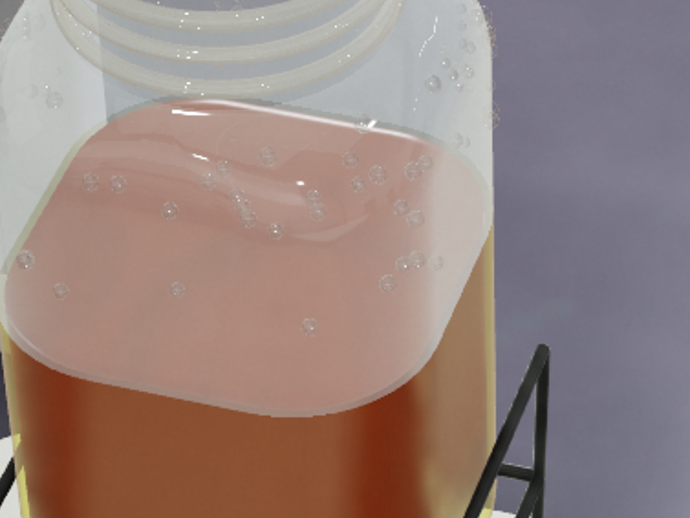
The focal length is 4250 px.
The distance between the lens and the dispenser wire stand located at 539,370 is one hundred thirty-one centimetres.
In this image, the depth of the point at 604,189 is roughly three hundred one centimetres.
The camera's distance to the point at 667,253 comes out to two hundred ninety-five centimetres.
Measured in 3D, the distance from the dispenser wire stand located at 539,370 to the point at 667,253 is one hundred sixty-five centimetres.
The distance between the lens and the point at 570,286 is two hundred ninety-three centimetres.
Seen from the camera, the point at 637,410 lies at a depth of two hundred eighty-three centimetres.
